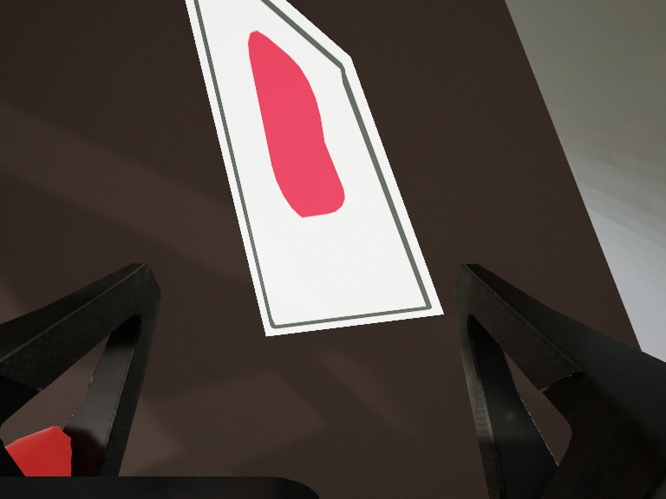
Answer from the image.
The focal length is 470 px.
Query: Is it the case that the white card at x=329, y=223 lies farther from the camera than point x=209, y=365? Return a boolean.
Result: false
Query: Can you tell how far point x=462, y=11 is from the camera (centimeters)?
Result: around 11.7 cm
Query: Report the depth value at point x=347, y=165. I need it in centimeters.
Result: around 12.8 cm
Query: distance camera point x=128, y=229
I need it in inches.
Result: around 5.5 in
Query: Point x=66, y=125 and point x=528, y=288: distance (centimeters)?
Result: around 14.1 cm
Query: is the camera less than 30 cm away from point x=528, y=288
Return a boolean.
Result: true
